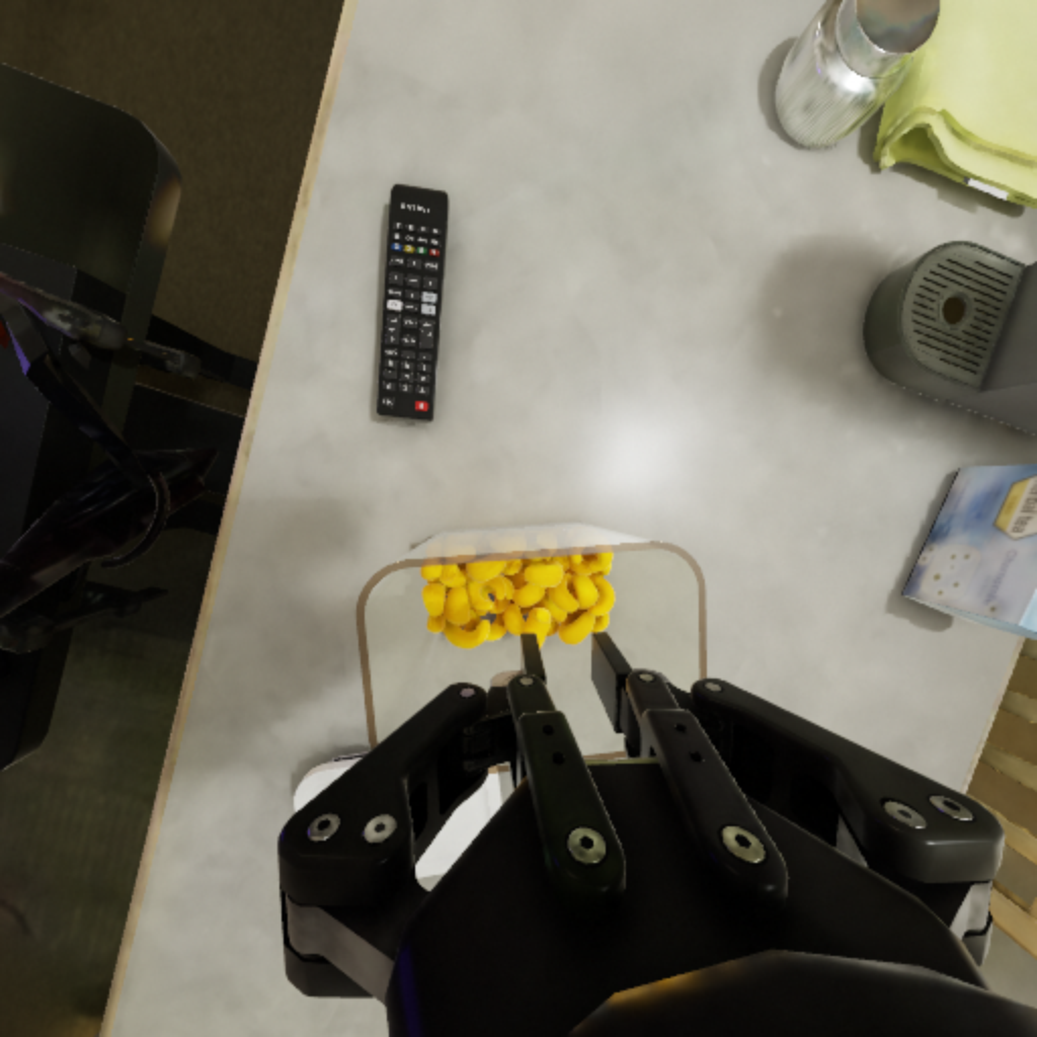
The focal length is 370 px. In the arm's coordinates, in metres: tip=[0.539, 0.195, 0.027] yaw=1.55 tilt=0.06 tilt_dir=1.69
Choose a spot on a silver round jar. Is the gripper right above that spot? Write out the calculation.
Silver round jar: pixel (827, 80)
Where the gripper would land: (531, 580)
Offset right in the image ≈ 0.212 m
Offset up in the image ≈ 0.364 m
Image right, in the arm's axes = (cos(yaw), sin(yaw)) = (cos(1.55), sin(1.55)) = (0.021, 1.000)
Image up, in the arm's axes = (-sin(yaw), cos(yaw)) = (-1.000, 0.021)
Move = offset right * image right + offset up * image up = 0.212 * (0.021, 1.000) + 0.364 * (-1.000, 0.021) = (-0.360, 0.220) m
Target = tip + move = (0.539, 0.195) + (-0.360, 0.220) = (0.179, 0.415) m
Distance to move = sqrt((-0.360)^2 + 0.220^2) = 0.422 m
Lined up (within 0.02 m)? 0.422 >= 0.02, so no
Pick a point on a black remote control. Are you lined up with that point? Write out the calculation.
Black remote control: pixel (422, 250)
Where the gripper would land: (531, 580)
Offset right in the image ≈ -0.079 m
Offset up in the image ≈ 0.244 m
Image right, in the arm's axes = (cos(yaw), sin(yaw)) = (cos(1.55), sin(1.55)) = (0.021, 1.000)
Image up, in the arm's axes = (-sin(yaw), cos(yaw)) = (-1.000, 0.021)
Move = offset right * image right + offset up * image up = -0.079 * (0.021, 1.000) + 0.244 * (-1.000, 0.021) = (-0.246, -0.074) m
Target = tip + move = (0.539, 0.195) + (-0.246, -0.074) = (0.293, 0.121) m
Distance to move = sqrt((-0.246)^2 + (-0.074)^2) = 0.257 m
Lined up (within 0.02 m)? 0.257 >= 0.02, so no
